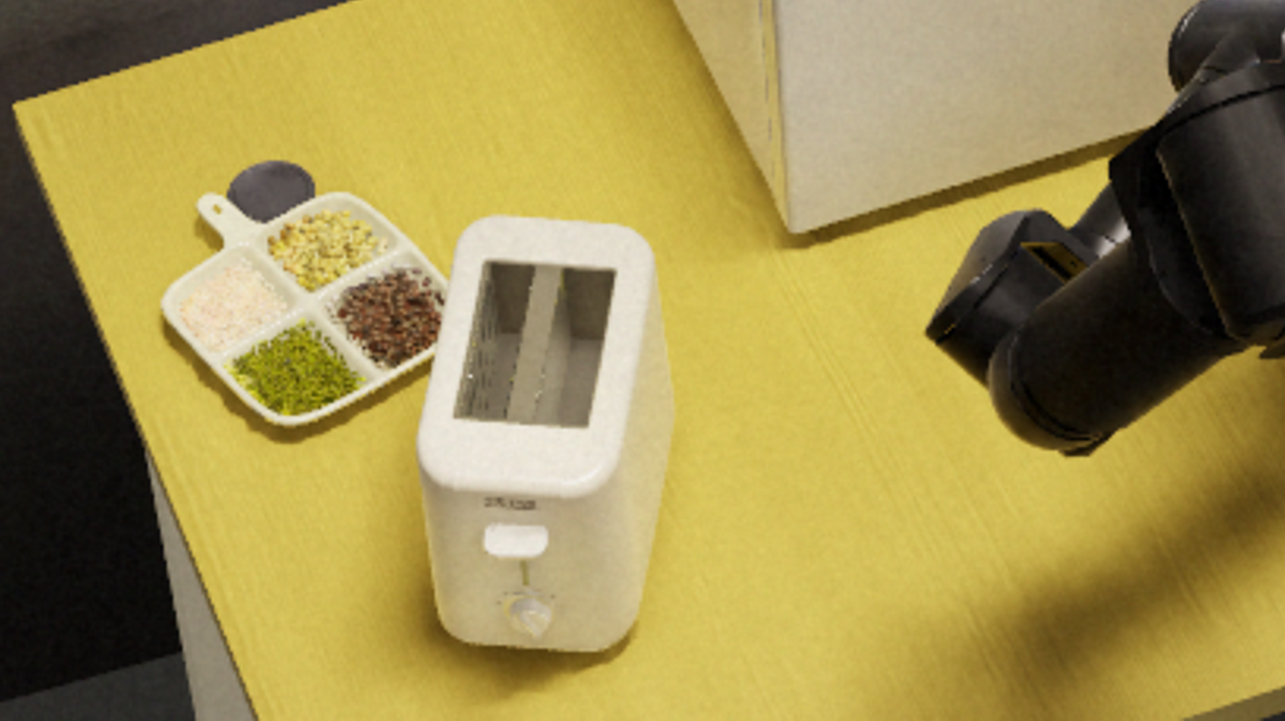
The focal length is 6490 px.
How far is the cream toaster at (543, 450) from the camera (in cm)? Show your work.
True size ≈ 26.8 cm
Edge pixels: (528, 648), (561, 220)
Apparent size = sqrt((561 - 528)^2 + (648 - 220)^2) = 429 px
Depth = focal length * true size / apparent size = 6490 * 26.8 / 429 = 405.4 cm
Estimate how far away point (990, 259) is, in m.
3.735
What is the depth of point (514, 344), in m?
4.092
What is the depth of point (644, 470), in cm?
402.6
